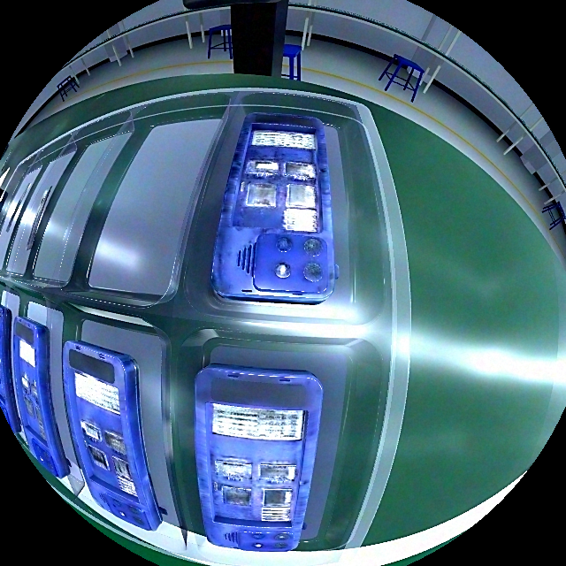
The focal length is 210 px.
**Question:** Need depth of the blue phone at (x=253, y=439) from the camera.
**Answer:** About 77 mm

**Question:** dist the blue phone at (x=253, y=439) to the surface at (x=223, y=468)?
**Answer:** About 24 mm

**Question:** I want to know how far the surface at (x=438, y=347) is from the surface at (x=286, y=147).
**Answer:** About 156 mm

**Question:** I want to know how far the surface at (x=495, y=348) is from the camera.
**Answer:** About 105 mm

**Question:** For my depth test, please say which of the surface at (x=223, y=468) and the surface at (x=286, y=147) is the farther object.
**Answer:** The surface at (x=286, y=147)

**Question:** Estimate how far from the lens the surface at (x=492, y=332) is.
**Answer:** About 108 mm

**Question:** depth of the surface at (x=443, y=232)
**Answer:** About 122 mm

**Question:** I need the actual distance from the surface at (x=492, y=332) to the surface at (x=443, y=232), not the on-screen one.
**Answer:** About 93 mm

